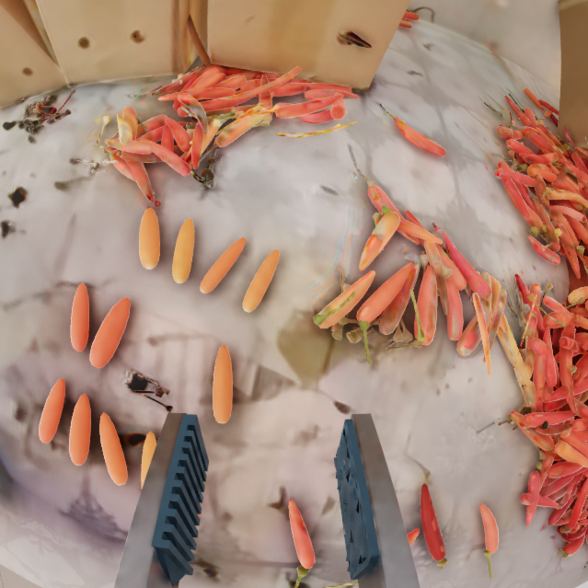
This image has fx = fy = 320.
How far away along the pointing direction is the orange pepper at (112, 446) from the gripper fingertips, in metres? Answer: Approx. 0.045 metres.
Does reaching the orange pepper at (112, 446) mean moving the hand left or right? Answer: I'm going with left.
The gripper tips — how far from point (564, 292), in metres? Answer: approx 0.313 metres
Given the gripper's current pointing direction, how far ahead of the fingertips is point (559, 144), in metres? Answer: Looks like 0.248 metres.
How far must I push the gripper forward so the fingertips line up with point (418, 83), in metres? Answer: About 0.293 metres.
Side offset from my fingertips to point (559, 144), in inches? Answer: From here, 13.2 inches to the right.
